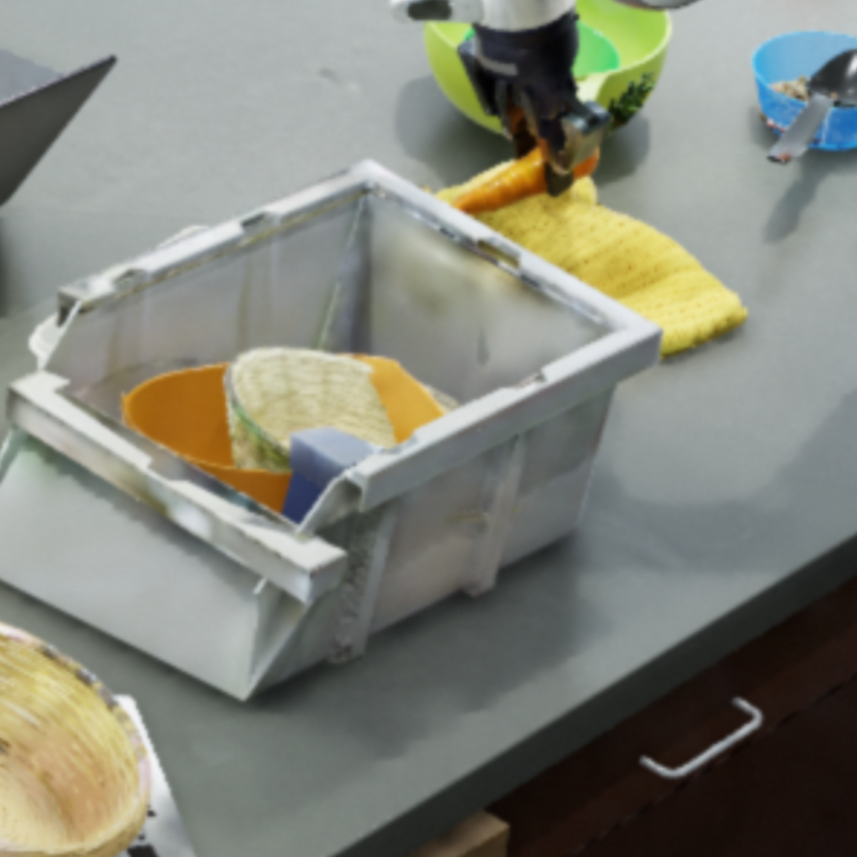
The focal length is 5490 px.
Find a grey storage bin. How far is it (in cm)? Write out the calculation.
Location: (519, 345)
Opposite edges: (58, 305), (541, 547)
Size in the image = √((541 − 58)² + (547 − 305)²) = 540 px
True size ≈ 35.8 cm
Distance from the camera = focal length × true size / size in the image = 5490 × 35.8 / 540 = 364.0 cm
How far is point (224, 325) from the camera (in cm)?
363.7
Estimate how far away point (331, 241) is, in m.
3.689
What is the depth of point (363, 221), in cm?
370.6
